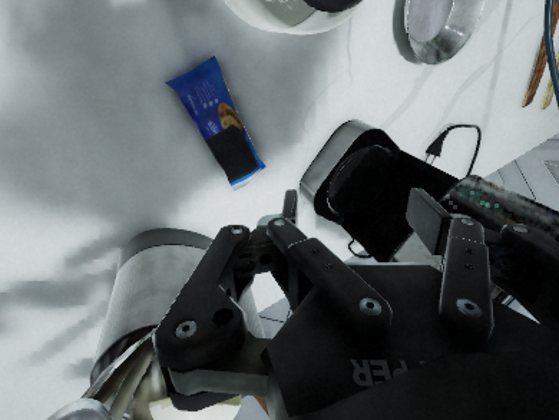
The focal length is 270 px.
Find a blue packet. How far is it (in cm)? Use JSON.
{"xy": [197, 86], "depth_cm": 24.7}
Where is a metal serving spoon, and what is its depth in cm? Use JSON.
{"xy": [76, 416], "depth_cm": 12.9}
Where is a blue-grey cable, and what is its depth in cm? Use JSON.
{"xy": [548, 13], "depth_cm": 35.2}
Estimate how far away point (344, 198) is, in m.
0.380
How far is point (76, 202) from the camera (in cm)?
26.0
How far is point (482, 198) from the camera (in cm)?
21.5
